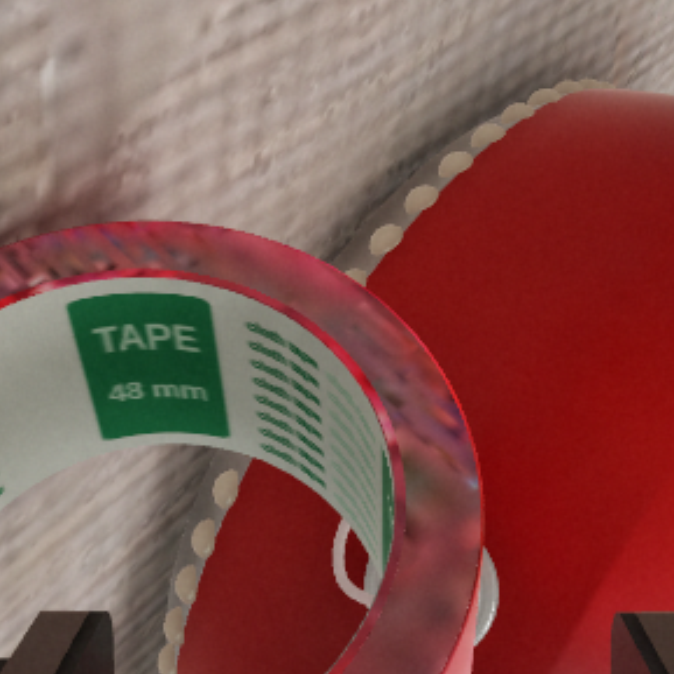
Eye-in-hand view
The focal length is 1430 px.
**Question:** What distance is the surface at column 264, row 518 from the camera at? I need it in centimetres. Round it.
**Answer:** 32 centimetres

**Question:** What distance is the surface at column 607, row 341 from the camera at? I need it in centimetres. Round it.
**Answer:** 30 centimetres

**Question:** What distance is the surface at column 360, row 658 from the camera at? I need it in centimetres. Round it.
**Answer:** 19 centimetres

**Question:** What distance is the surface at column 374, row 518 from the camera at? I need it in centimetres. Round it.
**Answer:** 24 centimetres

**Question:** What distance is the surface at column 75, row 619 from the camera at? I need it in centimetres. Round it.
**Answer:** 15 centimetres

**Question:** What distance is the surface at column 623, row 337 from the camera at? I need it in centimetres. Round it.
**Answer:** 30 centimetres

